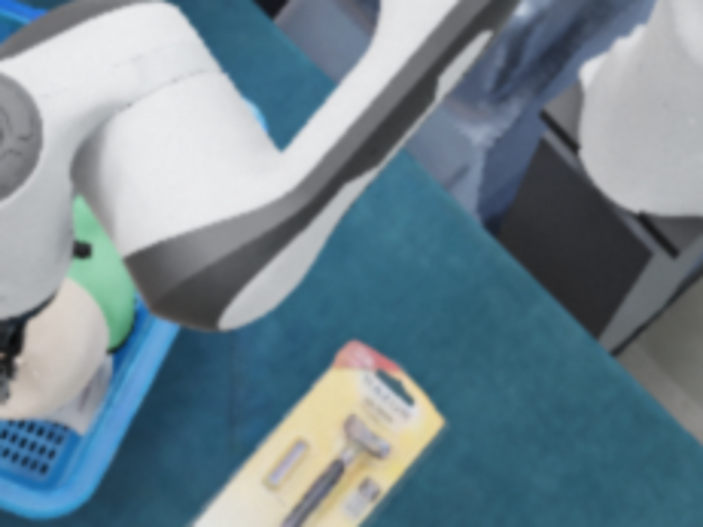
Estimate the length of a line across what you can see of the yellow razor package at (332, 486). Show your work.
Actual size ≈ 10.3 cm
Edge pixels: (271, 432), (373, 523)
Size in pixels = √((373 − 271)² + (523 − 432)²) = 137 px
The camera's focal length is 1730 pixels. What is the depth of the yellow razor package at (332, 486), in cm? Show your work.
Depth = focal length × actual size / size in pixels = 1730 × 10.3 / 137 = 130.1 cm
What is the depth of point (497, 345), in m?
1.377
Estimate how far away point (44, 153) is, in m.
0.806
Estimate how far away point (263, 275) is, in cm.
85.6
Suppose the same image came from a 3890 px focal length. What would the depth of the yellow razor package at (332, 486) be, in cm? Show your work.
Depth = focal length × actual size / size in pixels = 3890 × 10.3 / 137 = 292.5 cm
